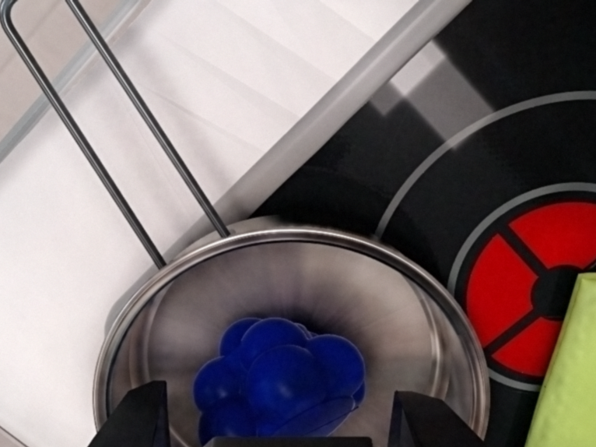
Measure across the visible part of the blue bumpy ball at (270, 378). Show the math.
True span ≈ 4.2 cm
Endpoints: (193, 386), (364, 369)
Span in the image = √((364 - 193)² + (386 - 369)²) = 172 px
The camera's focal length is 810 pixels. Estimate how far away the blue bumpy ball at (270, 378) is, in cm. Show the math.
Depth = focal length × true span / span in the image = 810 × 4.2 / 172 = 19.8 cm
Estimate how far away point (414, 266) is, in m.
0.19
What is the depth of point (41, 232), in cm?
21.9
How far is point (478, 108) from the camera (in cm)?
20.2
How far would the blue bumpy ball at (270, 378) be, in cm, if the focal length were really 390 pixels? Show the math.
Depth = focal length × true span / span in the image = 390 × 4.2 / 172 = 9.5 cm
